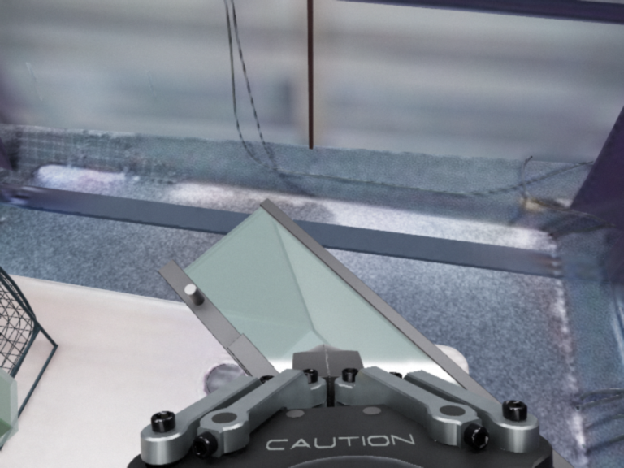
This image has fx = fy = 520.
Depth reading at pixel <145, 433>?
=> Roughly 0.111 m.
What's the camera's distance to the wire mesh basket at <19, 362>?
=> Roughly 0.503 m.
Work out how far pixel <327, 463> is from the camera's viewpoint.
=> Roughly 0.086 m.
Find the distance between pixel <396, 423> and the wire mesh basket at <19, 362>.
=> Roughly 0.491 m.
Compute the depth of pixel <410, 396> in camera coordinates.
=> Roughly 0.128 m.
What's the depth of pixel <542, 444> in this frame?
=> Roughly 0.113 m.
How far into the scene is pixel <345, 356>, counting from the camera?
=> Roughly 0.187 m.
